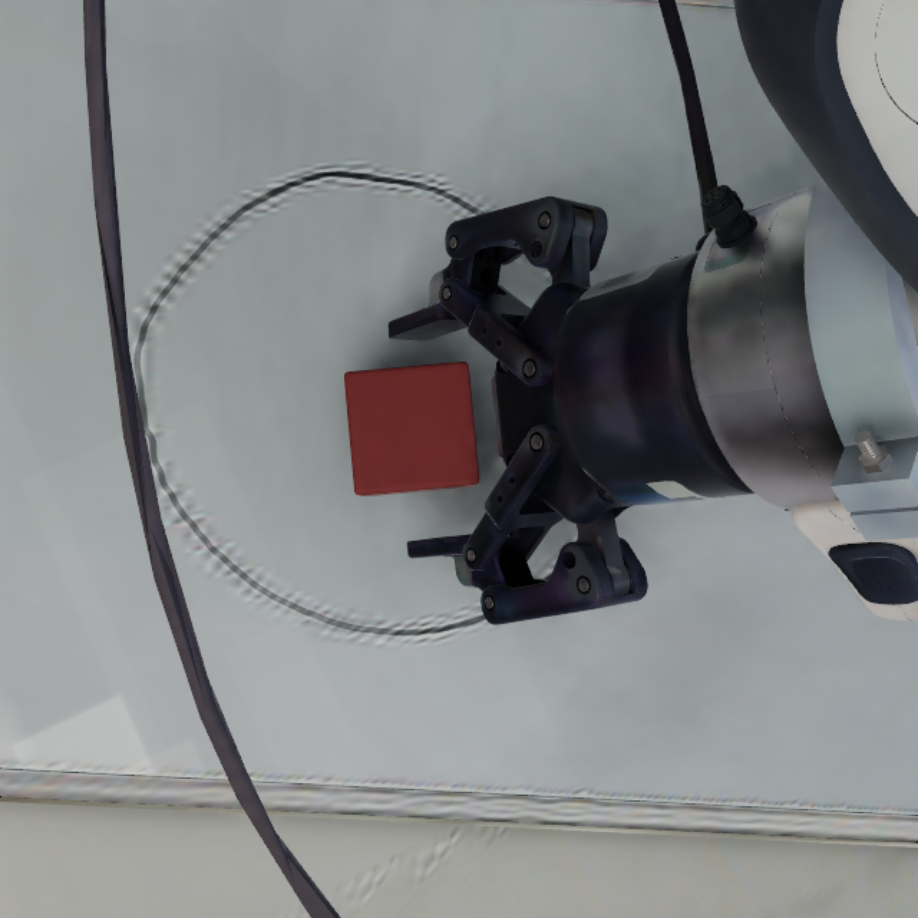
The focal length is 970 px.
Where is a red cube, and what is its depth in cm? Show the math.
Pixel: (389, 412)
Opposite edges: (348, 434), (474, 423)
Size in pixels = √((474 - 348)² + (434 - 423)²) = 126 px
True size ≈ 5.0 cm
Distance from the camera = focal length · true size / size in pixels = 970 · 5.0 / 126 = 38.5 cm
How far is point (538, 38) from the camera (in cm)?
45.0
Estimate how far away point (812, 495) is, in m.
0.26
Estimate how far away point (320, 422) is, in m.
0.44
